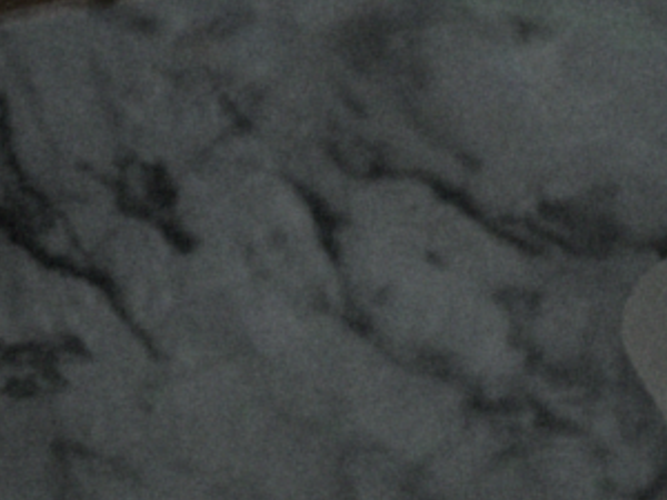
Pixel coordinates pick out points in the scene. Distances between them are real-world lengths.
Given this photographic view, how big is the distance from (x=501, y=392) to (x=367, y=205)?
68 mm

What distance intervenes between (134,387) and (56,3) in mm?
108

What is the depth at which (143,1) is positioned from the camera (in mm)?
322

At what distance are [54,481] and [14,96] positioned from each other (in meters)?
0.112

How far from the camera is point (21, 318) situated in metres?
0.346

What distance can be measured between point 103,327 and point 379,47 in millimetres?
108

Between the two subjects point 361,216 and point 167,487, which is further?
point 167,487

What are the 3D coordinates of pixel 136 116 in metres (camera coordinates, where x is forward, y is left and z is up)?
(0.331, 0.052, 0.035)

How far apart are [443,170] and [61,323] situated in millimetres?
114

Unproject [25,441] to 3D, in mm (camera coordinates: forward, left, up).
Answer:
(357, 88, -54)

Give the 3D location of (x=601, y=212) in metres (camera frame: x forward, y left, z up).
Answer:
(0.343, -0.073, 0.010)

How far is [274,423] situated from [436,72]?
0.360ft

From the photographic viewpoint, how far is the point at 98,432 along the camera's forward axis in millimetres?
357

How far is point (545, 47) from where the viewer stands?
329 millimetres

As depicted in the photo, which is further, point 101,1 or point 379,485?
point 379,485

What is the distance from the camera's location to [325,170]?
33.7 centimetres

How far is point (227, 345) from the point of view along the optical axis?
351 mm

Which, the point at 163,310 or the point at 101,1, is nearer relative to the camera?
the point at 101,1

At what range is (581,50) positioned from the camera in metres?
0.329

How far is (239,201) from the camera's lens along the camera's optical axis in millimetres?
338

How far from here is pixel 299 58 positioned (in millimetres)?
327
